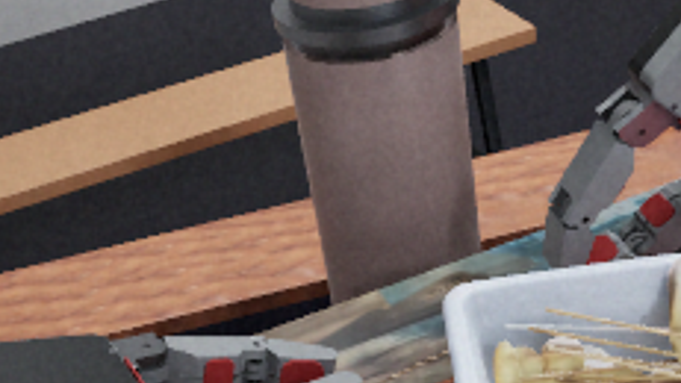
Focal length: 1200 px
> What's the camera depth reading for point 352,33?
984 millimeters
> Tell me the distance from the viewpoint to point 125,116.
2000 millimeters
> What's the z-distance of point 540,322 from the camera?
808 millimeters
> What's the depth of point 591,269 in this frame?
796 millimeters
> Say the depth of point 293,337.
937 millimeters
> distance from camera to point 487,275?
969 millimeters
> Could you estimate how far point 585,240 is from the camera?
899 millimeters
